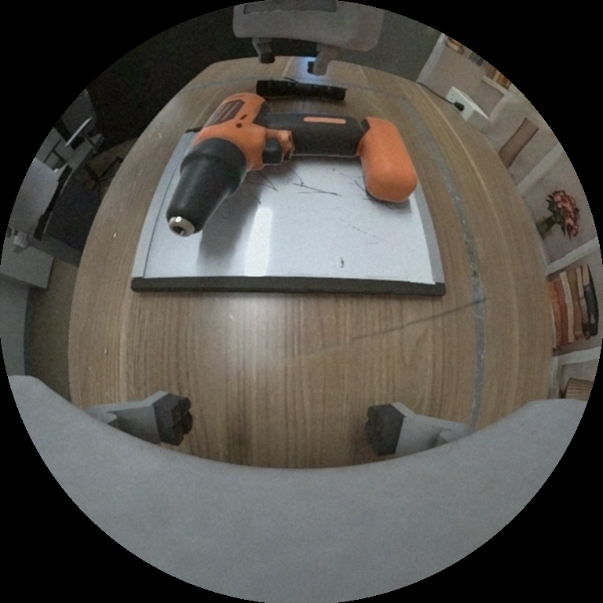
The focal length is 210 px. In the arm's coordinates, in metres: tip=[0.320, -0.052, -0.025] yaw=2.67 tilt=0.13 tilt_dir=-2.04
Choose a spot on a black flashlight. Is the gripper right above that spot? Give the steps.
Black flashlight: pixel (302, 90)
Where the gripper would land: (281, 386)
Gap right in the image ≈ 0.001 m
Gap up in the image ≈ 0.373 m
Image right, in the arm's axes = (cos(yaw), sin(yaw)) = (cos(2.67), sin(2.67)) = (-0.891, 0.454)
Image up, in the arm's axes = (-sin(yaw), cos(yaw)) = (-0.454, -0.891)
Move = gap right × image right + gap up × image up = 0.001 × (-0.891, 0.454) + 0.373 × (-0.454, -0.891) = (-0.170, -0.332) m
New position = tip + move = (0.320, -0.052) + (-0.170, -0.332) = (0.150, -0.384) m
Distance to move = √((-0.170)² + (-0.332)²) = 0.373 m
Lined up (within 0.02 m)? 0.373 ≥ 0.02, so no
